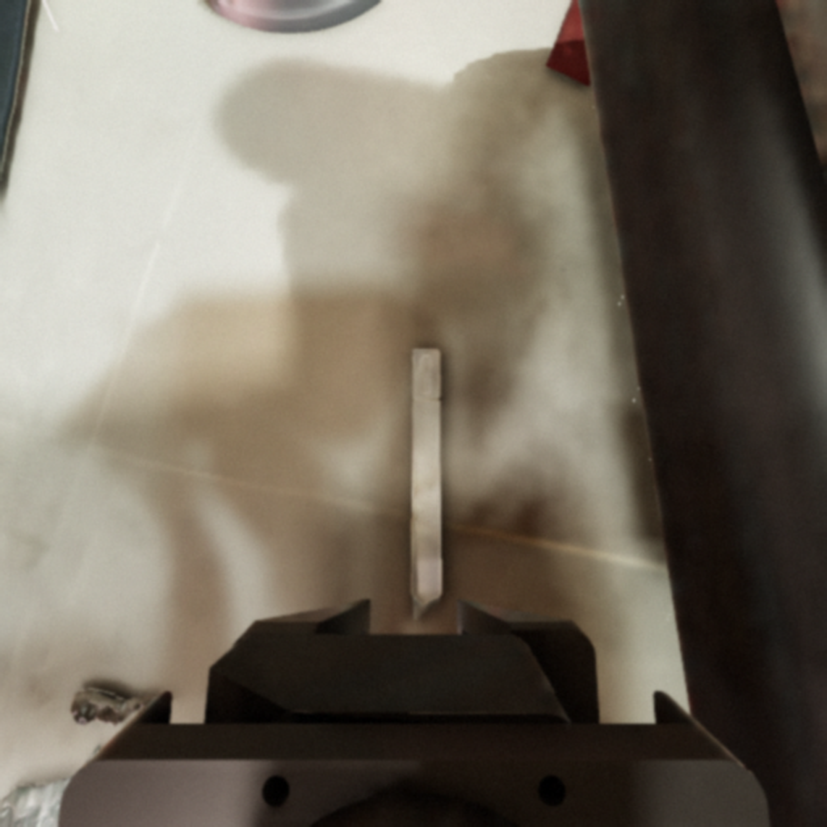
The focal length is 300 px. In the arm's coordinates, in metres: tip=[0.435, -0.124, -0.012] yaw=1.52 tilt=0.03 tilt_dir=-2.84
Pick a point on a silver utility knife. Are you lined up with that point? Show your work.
Silver utility knife: at (423, 382)
Where the gripper would land: (414, 578)
Offset right in the picture: about 0.007 m
Offset up in the picture: about 0.122 m
Picture right, in the arm's axes = (cos(yaw), sin(yaw)) = (cos(1.52), sin(1.52)) = (0.051, 0.999)
Picture up, in the arm's axes = (-sin(yaw), cos(yaw)) = (-0.999, 0.051)
Move = offset right * picture right + offset up * picture up = 0.007 * (0.051, 0.999) + 0.122 * (-0.999, 0.051) = (-0.122, 0.013) m
Goal = tip + move = (0.435, -0.124) + (-0.122, 0.013) = (0.313, -0.111) m
Distance to move = sqrt((-0.122)^2 + 0.013^2) = 0.123 m
Lined up (within 0.02 m)? 0.123 >= 0.02, so no
